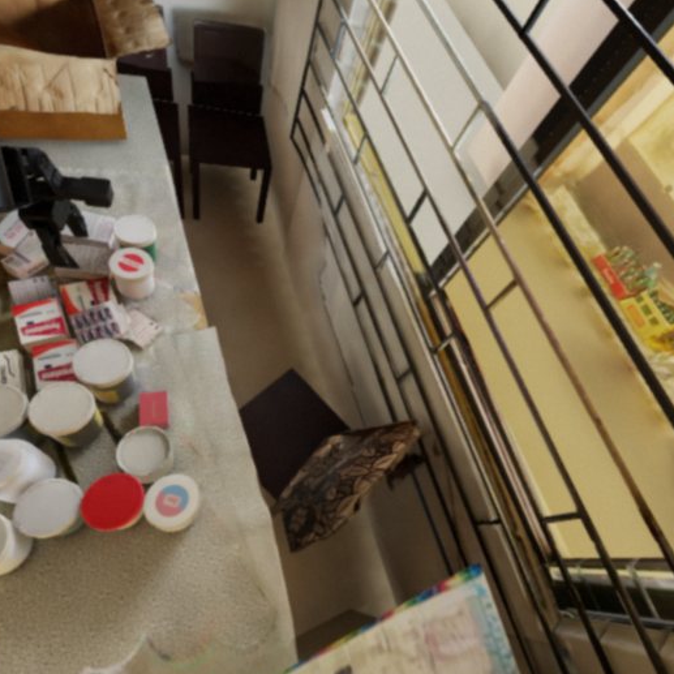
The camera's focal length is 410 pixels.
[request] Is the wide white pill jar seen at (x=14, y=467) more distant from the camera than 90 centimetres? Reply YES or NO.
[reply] NO
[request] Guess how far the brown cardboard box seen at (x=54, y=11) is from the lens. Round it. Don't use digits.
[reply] one hundred eleven centimetres
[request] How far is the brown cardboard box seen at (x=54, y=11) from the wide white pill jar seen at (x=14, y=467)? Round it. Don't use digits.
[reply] one hundred thirteen centimetres
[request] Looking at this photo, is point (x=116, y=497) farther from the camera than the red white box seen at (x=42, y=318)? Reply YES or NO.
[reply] NO
